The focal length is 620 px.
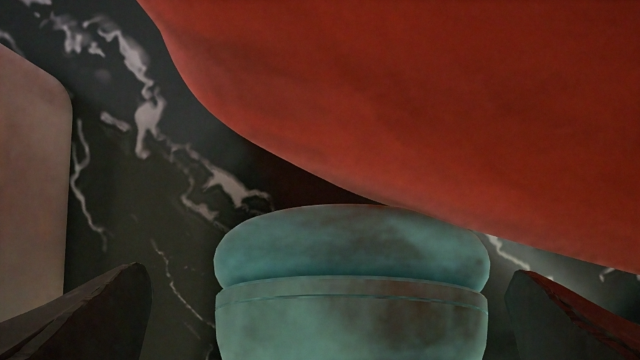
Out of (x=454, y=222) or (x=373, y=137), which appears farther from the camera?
(x=454, y=222)

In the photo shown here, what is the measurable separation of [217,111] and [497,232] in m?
0.067

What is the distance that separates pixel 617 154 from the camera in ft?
0.210

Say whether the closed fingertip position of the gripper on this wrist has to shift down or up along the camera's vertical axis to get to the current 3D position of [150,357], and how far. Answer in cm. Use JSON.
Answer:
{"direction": "down", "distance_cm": 4.4}

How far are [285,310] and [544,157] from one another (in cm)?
8.3

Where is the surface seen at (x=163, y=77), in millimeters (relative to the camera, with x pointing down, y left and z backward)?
(-38, 58, -227)

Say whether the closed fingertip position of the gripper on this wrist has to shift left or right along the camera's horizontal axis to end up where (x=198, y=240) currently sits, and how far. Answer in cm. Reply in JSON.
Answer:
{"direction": "left", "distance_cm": 4.5}

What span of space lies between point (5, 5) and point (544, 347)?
8.61 inches

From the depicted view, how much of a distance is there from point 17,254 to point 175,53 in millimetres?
104

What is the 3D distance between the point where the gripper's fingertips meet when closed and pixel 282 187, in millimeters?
82

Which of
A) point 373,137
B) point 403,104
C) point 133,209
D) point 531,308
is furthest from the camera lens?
point 133,209

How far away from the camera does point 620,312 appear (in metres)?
0.215

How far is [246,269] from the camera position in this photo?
0.153 meters

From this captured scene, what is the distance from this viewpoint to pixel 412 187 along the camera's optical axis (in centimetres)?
12.1

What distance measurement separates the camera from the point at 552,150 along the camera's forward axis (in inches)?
2.78

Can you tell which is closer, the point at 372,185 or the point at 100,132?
the point at 372,185

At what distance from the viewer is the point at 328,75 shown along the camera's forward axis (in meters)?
0.075

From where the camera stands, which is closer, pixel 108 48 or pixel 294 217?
pixel 294 217

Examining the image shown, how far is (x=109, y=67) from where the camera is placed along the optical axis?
0.228 metres

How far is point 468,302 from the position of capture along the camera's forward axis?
151mm

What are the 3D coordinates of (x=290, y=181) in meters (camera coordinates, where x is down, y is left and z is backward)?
(0.001, 0.010, -0.222)

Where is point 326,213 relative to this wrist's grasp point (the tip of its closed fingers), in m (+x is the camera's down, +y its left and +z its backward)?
(-0.011, 0.000, -0.004)

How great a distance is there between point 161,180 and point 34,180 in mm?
43

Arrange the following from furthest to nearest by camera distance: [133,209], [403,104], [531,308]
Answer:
[133,209] > [531,308] > [403,104]

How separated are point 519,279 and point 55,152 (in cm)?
15.7

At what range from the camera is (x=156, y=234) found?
8.68 inches

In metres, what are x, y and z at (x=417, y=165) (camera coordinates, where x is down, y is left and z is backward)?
(-0.002, -0.016, -0.103)
